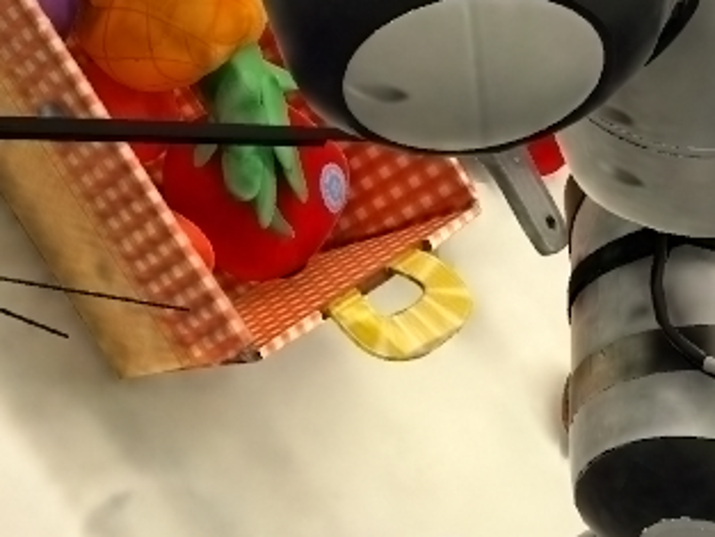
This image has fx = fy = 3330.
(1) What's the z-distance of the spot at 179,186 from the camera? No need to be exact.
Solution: Around 148 cm
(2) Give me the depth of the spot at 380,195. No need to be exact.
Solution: Around 152 cm
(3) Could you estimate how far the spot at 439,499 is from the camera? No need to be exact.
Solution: Around 156 cm
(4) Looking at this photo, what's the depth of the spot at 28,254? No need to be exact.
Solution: Around 146 cm
